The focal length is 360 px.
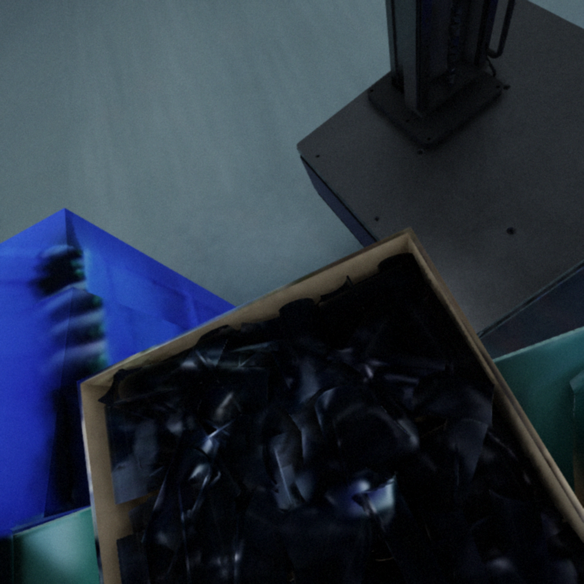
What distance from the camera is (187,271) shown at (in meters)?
1.274

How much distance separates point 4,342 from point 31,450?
14.0 centimetres

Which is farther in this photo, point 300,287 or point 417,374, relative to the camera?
point 300,287

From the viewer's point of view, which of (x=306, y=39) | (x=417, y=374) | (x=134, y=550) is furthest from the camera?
(x=306, y=39)

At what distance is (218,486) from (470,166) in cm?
64.6

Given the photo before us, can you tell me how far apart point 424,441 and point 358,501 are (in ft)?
0.165

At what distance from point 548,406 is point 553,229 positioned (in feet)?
1.529

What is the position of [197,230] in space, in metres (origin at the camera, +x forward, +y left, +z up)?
(1.315, 0.347, 0.224)

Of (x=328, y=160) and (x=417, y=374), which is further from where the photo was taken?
(x=328, y=160)

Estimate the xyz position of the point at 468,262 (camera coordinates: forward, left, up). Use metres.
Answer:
(0.581, -0.285, 0.047)

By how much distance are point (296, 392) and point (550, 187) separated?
1.958 feet

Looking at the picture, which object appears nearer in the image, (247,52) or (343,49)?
(343,49)

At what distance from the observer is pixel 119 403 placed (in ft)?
0.723

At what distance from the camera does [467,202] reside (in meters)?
0.611

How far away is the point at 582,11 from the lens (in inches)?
43.11

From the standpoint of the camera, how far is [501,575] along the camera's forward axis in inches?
6.11

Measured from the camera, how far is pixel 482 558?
0.546 feet

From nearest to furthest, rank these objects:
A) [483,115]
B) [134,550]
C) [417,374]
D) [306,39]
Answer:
[417,374], [134,550], [483,115], [306,39]

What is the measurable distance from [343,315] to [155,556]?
0.586 ft

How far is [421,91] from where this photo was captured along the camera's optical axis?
1.941ft

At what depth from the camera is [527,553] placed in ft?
0.506

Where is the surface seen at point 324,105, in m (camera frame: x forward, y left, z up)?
(1.304, -0.117, 0.678)

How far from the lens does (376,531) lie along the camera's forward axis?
0.565 feet
